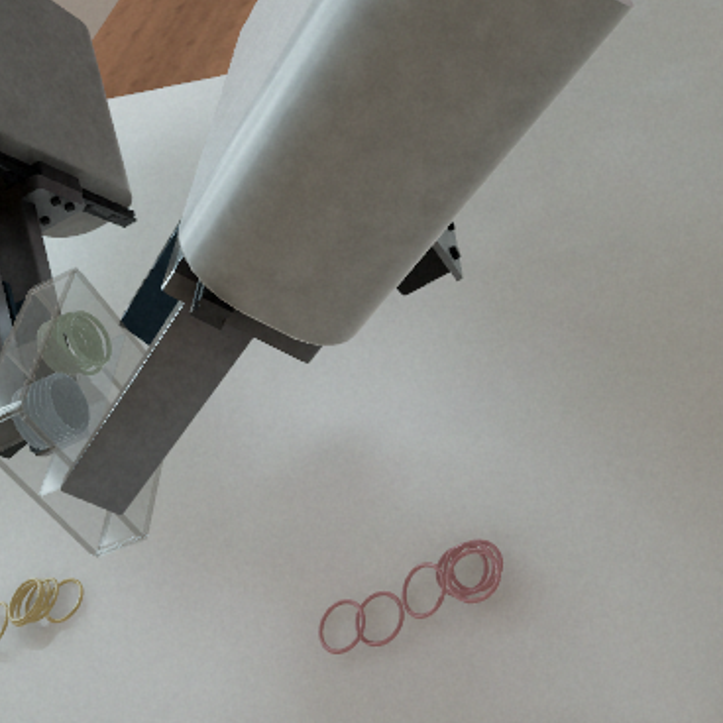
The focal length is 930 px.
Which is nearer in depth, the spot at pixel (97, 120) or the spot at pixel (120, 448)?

the spot at pixel (120, 448)

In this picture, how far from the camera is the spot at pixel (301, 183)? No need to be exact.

around 17 centimetres

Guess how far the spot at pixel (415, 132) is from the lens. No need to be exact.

around 16 centimetres

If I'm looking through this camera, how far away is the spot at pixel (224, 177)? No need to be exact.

around 18 centimetres

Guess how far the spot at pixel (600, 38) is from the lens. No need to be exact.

around 15 centimetres

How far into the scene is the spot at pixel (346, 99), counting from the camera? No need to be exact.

around 16 centimetres

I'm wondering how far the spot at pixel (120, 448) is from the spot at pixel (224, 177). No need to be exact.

around 11 centimetres

